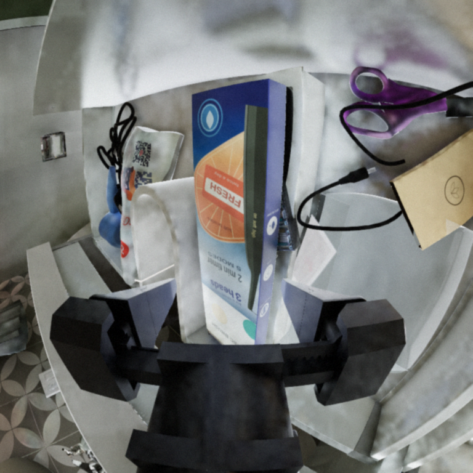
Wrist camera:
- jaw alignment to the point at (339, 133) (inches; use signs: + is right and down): (+3.6, -4.8)
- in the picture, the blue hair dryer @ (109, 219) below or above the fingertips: above
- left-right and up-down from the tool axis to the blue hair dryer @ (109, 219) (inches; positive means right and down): (-10.2, +0.6)
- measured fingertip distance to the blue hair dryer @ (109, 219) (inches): 14.6
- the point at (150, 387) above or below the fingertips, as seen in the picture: below
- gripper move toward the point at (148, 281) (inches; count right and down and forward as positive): (-5.3, +3.5, +5.7)
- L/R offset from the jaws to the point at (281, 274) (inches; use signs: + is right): +1.8
